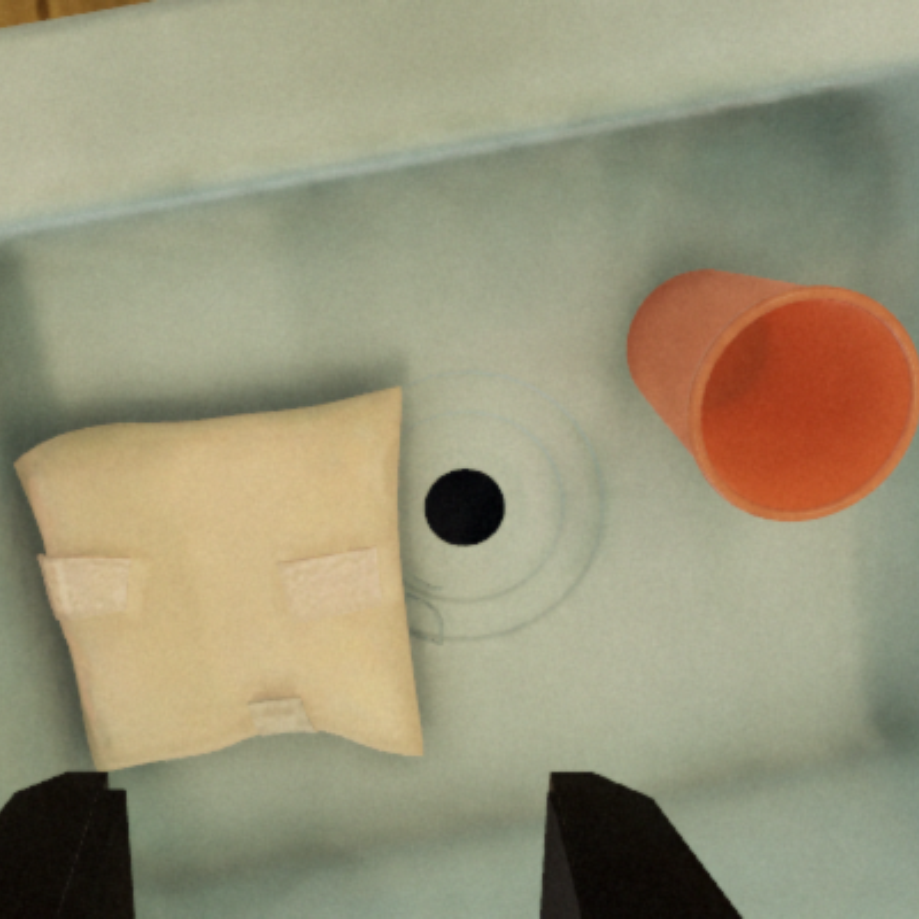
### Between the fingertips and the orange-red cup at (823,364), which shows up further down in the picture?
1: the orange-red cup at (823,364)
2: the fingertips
2

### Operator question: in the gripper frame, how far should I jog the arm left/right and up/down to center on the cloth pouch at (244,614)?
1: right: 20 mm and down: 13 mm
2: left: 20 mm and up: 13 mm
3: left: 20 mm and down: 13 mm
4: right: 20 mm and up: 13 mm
3

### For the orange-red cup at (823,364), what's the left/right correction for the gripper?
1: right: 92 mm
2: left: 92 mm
1

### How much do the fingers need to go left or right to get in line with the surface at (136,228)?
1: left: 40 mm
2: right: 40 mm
1

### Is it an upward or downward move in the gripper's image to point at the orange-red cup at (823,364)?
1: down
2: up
2

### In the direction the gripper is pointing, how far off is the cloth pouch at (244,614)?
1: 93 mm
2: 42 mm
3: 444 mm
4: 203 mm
1

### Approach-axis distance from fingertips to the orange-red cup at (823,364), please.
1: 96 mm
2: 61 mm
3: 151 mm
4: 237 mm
1

